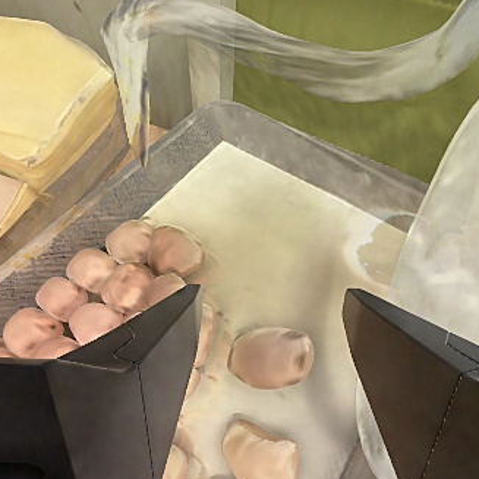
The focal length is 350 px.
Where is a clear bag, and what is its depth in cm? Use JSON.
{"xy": [132, 21], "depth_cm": 22.6}
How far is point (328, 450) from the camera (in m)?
0.195
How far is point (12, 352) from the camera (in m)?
0.203
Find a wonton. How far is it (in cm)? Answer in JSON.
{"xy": [242, 441], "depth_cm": 18.4}
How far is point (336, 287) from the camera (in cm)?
24.7
